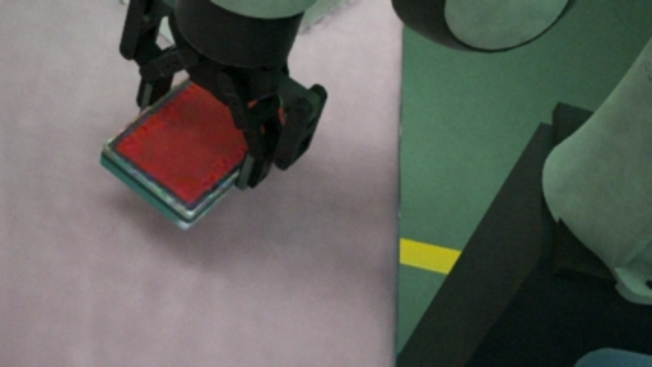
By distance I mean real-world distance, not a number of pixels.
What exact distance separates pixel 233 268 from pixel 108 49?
0.684 ft

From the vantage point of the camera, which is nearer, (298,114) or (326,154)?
(298,114)

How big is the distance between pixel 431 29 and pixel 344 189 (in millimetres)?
302

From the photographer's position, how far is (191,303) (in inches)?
31.23

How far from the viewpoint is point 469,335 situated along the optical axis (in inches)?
40.72

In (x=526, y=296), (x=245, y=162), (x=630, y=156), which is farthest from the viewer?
(x=526, y=296)

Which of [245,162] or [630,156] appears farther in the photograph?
[630,156]

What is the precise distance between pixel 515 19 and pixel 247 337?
304mm

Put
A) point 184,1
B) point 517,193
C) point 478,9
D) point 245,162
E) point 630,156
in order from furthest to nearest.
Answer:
1. point 517,193
2. point 630,156
3. point 245,162
4. point 184,1
5. point 478,9

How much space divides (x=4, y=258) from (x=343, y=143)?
0.888 feet

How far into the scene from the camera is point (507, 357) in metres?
1.007

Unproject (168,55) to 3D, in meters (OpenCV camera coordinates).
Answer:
(-0.099, -0.080, 0.768)

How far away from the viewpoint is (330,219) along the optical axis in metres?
0.869

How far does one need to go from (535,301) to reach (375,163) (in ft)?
0.548

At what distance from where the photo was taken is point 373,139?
930 millimetres

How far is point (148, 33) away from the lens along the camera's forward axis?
0.806 meters

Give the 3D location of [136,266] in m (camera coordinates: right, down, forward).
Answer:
(-0.124, 0.054, 0.800)

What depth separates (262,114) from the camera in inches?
30.44

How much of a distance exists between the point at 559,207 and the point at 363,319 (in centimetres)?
19.2

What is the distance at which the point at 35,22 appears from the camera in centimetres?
91.0

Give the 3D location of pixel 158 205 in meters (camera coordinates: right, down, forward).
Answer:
(-0.108, 0.014, 0.786)

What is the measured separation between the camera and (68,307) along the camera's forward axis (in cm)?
76.7

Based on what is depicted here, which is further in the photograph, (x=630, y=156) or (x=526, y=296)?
(x=526, y=296)
